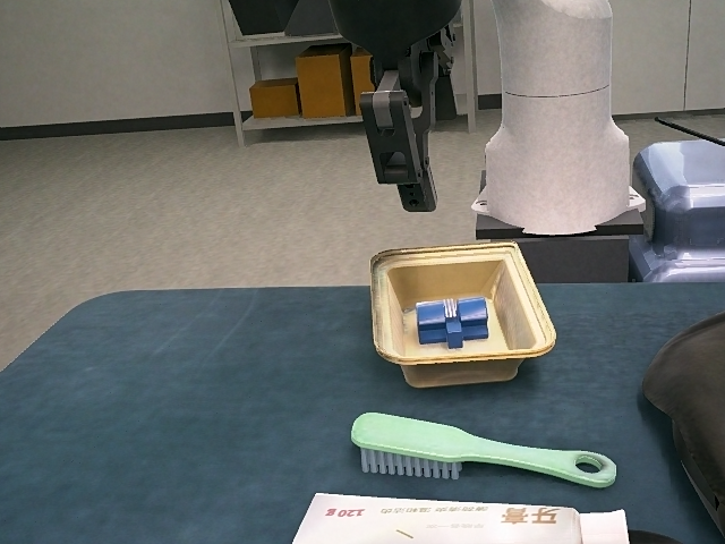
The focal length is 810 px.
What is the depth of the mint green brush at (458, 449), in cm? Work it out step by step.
Real span ≈ 16.3 cm
Edge pixels: (352, 441), (613, 463)
Apparent span = √((613 - 352)² + (463 - 441)²) = 262 px
Distance from the camera = focal length × real span / apparent span = 810 × 16.3 / 262 = 50.4 cm
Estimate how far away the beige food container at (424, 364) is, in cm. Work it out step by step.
Real span ≈ 13.2 cm
Edge pixels: (372, 321), (544, 307)
Apparent span = √((544 - 372)² + (321 - 307)²) = 173 px
Distance from the camera = focal length × real span / apparent span = 810 × 13.2 / 173 = 61.8 cm
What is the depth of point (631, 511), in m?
0.47
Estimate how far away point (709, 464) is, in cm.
44.2
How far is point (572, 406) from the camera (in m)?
0.56
